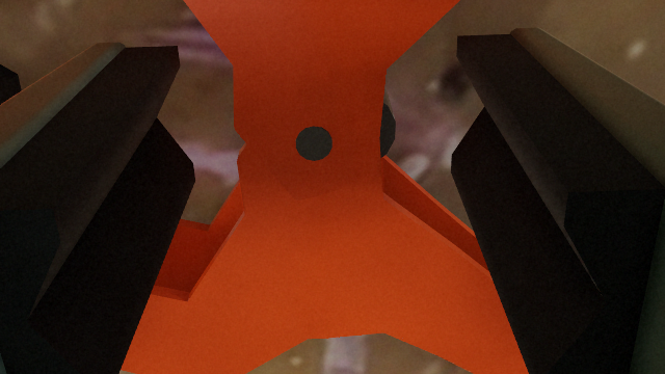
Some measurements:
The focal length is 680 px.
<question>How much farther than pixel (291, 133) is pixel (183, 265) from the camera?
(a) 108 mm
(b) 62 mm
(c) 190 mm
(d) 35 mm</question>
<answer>(d) 35 mm</answer>
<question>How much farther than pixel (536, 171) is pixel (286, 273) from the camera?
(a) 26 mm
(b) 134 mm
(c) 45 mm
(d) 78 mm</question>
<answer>(c) 45 mm</answer>
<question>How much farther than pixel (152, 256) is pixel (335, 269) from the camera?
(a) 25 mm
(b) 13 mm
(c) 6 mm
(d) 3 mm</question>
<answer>(a) 25 mm</answer>
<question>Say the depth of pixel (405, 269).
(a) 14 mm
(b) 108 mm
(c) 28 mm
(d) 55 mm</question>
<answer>(b) 108 mm</answer>
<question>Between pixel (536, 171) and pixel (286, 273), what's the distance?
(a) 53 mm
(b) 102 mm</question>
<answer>(a) 53 mm</answer>
